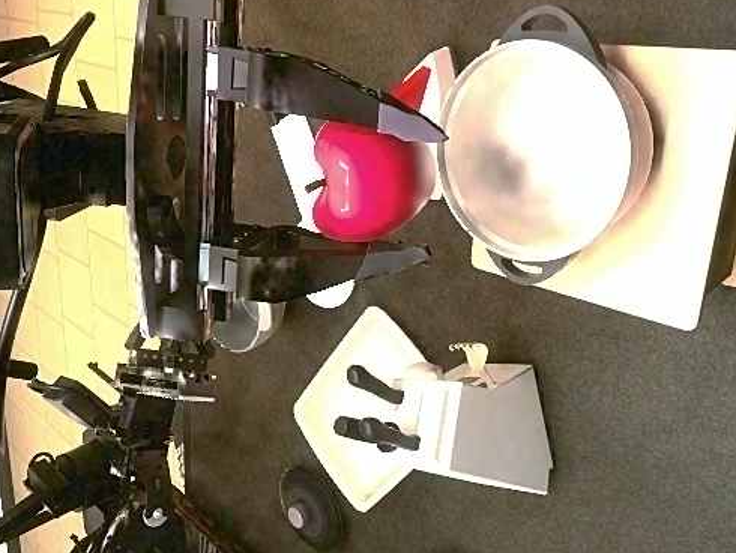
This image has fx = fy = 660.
> Between the cream pot at (547,184) and the white knife block at (487,432), which is at greater depth?
the white knife block
> Tell me the distance from the viewpoint to the toy paring knife at (356,373).
approximately 48.9 centimetres
> I want to know how far the black lid at (314,528) is from the camera.
approximately 82.1 centimetres
> Taking 100 centimetres as the threshold, is the toy fork at (476,352) beyond it from the camera?
no
> What's nearer the camera in this picture, pixel (371,155) or pixel (729,319)?
pixel (371,155)
> Depth reading at the toy kitchen knife at (376,429)?
approximately 46.4 centimetres
> Tell which is farther away: pixel (72,456) or pixel (335,142).
pixel (72,456)
